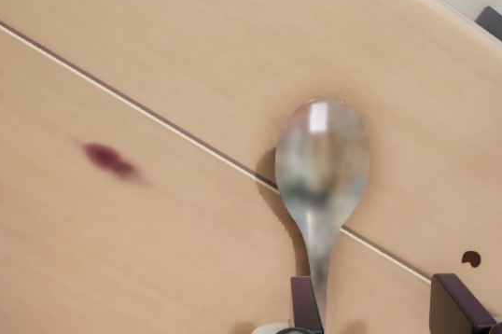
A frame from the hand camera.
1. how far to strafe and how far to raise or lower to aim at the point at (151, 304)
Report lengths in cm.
8.1 cm to the left, then 1.9 cm down.
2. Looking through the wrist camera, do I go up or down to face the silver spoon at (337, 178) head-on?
Up.
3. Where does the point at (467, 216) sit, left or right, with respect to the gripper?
Right.
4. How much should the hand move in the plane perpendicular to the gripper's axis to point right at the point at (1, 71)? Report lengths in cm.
12.6 cm to the left, then 7.2 cm up.
